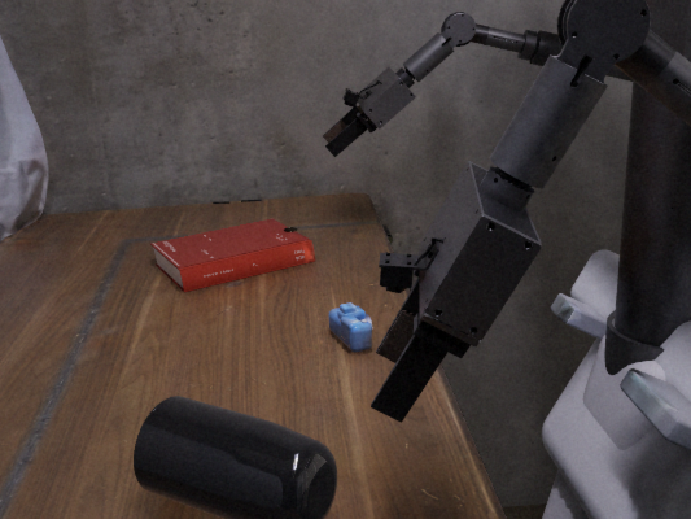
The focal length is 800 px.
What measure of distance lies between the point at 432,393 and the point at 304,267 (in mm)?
465

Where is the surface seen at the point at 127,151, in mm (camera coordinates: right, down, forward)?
(-467, -232, 1711)

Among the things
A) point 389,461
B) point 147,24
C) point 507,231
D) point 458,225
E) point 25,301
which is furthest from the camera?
point 147,24

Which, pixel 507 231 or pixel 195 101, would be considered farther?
pixel 195 101

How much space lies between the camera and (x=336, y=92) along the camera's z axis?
170.7 cm

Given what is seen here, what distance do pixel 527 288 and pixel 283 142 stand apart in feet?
2.179

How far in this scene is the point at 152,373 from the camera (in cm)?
101.7

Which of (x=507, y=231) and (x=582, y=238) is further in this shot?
(x=582, y=238)

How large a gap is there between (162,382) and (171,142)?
0.837m

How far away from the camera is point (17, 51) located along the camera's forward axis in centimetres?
162.4

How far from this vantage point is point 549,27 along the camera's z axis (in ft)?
5.572

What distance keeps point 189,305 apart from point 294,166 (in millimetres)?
613

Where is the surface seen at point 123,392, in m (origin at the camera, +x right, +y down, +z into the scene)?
(-0.270, 0.162, 0.972)

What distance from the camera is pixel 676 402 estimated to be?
0.951 m

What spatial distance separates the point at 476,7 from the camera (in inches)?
65.82

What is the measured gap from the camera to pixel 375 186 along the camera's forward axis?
1782 mm

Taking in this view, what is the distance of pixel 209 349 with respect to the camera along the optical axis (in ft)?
3.520
